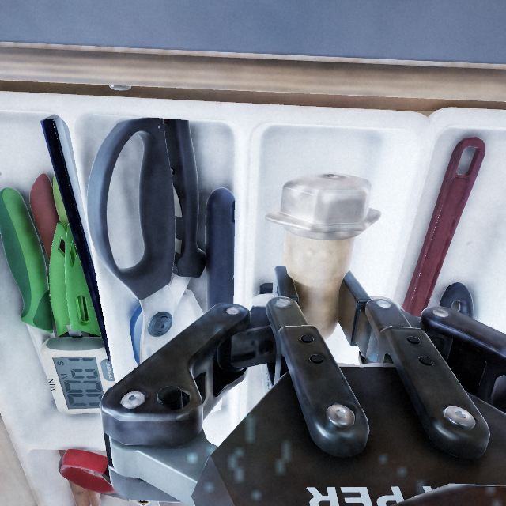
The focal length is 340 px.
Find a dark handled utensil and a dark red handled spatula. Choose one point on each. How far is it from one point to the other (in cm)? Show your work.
Dark handled utensil: pixel (224, 266), depth ≈ 23.6 cm
Dark red handled spatula: pixel (449, 200), depth ≈ 23.6 cm
Offset across the image ≈ 16.0 cm
Depth offset = 23.6 - 23.6 = 0.0 cm
Straight-line distance = √(offset across the image² + depth offset²) = √(16.0² + 0.0²) = 16.0 cm
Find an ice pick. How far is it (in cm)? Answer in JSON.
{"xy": [314, 245], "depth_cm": 13.7}
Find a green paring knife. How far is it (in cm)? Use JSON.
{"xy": [27, 272], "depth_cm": 25.0}
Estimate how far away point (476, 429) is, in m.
0.07
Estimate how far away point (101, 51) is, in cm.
13.1
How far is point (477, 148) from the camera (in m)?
0.22
